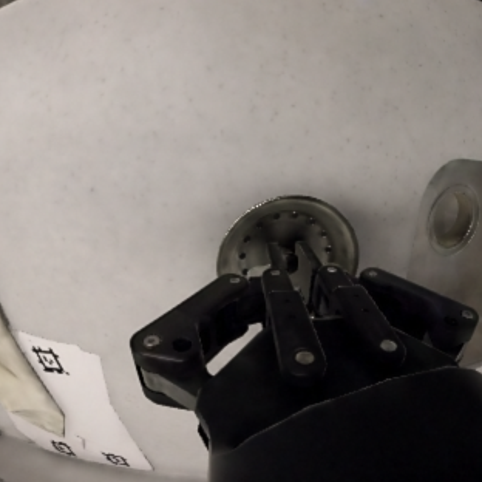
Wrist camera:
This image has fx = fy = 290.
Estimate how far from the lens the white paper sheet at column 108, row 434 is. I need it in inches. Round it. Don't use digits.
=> twelve inches
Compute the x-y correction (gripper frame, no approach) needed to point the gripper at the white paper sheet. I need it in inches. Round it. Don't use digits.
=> left eight inches / down twelve inches
